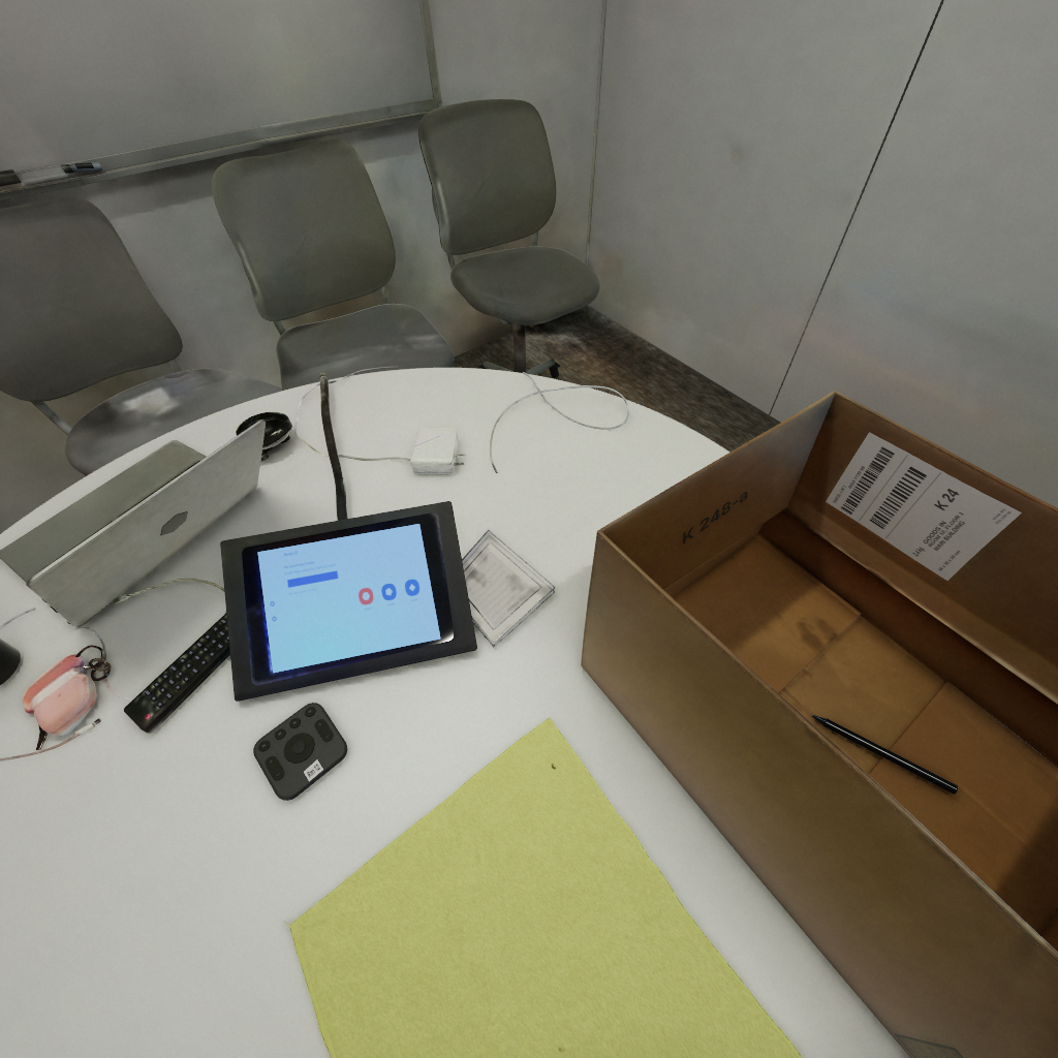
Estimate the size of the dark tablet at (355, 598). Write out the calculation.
True span: about 29.6 cm
Edge pixels: (227, 621), (464, 579)
Span in the image = sqrt((464 - 227)^2 + (621 - 579)^2) = 241 px
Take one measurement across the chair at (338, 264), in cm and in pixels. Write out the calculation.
True span: about 46.3 cm
Edge pixels: (253, 296), (393, 245)
Span in the image = sqrt((393 - 253)^2 + (296 - 245)^2) = 149 px
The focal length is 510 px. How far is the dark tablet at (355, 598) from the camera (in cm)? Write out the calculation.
Distance from the camera = focal length * true span / span in the image = 510 * 29.6 / 241 = 62.6 cm
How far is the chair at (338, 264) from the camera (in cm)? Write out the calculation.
Distance from the camera = focal length * true span / span in the image = 510 * 46.3 / 149 = 158.5 cm
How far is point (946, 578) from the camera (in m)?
0.56
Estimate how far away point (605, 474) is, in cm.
87.5
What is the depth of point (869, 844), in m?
0.34
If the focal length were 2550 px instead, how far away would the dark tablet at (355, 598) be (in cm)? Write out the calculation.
Distance from the camera = focal length * true span / span in the image = 2550 * 29.6 / 241 = 313.2 cm
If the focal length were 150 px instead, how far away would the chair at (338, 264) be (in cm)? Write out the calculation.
Distance from the camera = focal length * true span / span in the image = 150 * 46.3 / 149 = 46.6 cm
